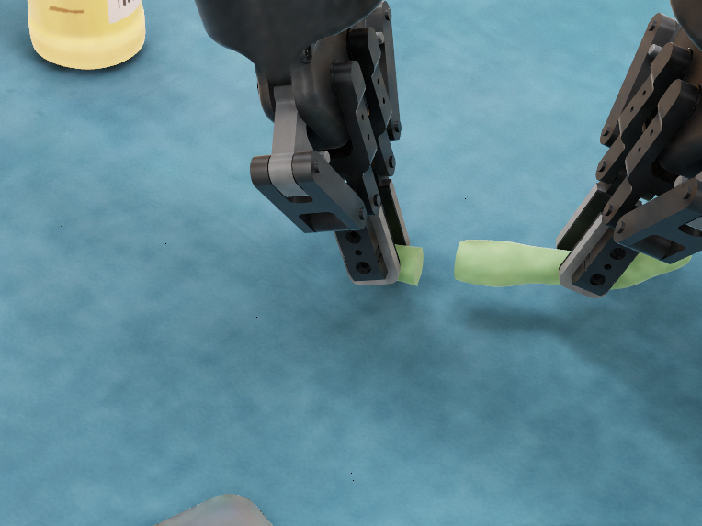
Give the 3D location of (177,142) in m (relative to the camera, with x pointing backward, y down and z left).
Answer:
(-0.729, -0.060, 0.087)

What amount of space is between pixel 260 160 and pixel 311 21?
54 millimetres

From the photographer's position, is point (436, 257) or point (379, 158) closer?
point (379, 158)

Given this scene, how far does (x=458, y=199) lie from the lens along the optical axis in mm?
700

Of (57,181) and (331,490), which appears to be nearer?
(331,490)

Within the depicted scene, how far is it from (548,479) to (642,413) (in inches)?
2.21

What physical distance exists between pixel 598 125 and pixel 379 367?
0.712ft

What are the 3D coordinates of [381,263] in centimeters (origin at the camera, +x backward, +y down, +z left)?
(-60.6, 0.0, -1.3)

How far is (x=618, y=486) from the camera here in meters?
0.56

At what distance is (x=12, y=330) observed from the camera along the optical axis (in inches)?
24.42

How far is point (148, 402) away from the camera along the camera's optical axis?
0.59 metres

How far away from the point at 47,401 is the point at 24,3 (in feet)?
1.05

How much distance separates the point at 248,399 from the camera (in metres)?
0.59

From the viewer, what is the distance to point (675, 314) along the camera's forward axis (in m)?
0.64

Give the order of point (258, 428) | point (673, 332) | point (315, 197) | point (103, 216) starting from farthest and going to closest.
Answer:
point (103, 216), point (673, 332), point (258, 428), point (315, 197)

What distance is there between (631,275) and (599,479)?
0.313ft

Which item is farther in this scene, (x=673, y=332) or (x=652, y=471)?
(x=673, y=332)

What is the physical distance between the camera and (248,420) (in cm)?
58.4

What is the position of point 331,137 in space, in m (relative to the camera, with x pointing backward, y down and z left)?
(-0.557, -0.048, 0.008)

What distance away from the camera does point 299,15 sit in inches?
20.40

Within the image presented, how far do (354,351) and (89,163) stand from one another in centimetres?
18.3

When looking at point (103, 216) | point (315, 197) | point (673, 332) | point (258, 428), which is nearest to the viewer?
point (315, 197)

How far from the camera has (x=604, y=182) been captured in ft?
1.98
